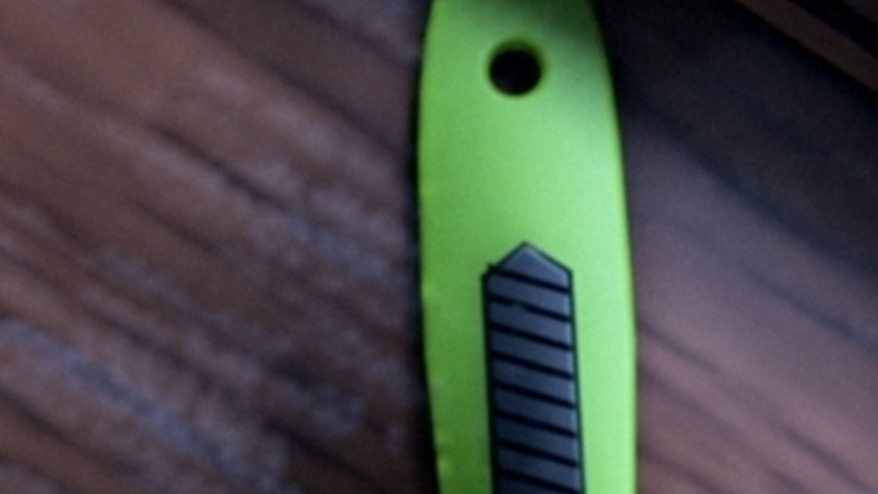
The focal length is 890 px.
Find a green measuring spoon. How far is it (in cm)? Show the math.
Location: (494, 223)
Endpoints: (429, 386), (633, 379)
Apparent span = sqrt((633 - 429)^2 + (386 - 379)^2) = 204 px
Actual span: about 1.9 cm
Depth = focal length * actual span / apparent span = 890 * 1.9 / 204 = 8.3 cm
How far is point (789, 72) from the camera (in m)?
0.09
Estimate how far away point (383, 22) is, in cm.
9.2
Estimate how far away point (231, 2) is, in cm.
9.2
